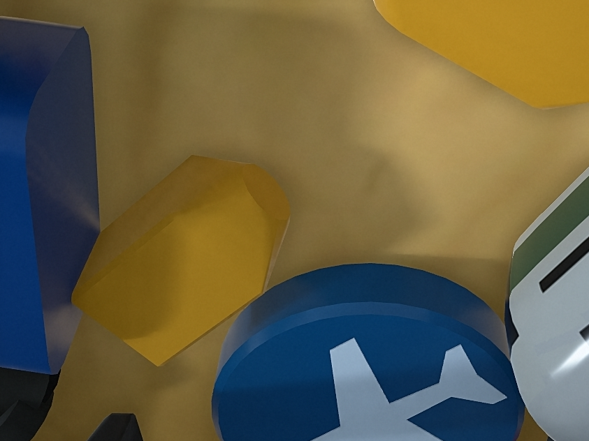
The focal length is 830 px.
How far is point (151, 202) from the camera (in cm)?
9.0
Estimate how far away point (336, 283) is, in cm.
9.7
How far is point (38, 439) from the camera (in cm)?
12.6
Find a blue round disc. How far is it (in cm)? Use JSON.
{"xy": [387, 372], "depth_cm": 10.0}
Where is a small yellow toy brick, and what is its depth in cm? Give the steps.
Pixel: (157, 292)
Edge pixels: (105, 327), (277, 182)
Apparent size = sqrt((277 - 105)^2 + (327 - 182)^2) = 225 px
Real size: about 2.4 cm
Distance = focal length * real size / apparent size = 830 * 2.4 / 225 = 8.9 cm
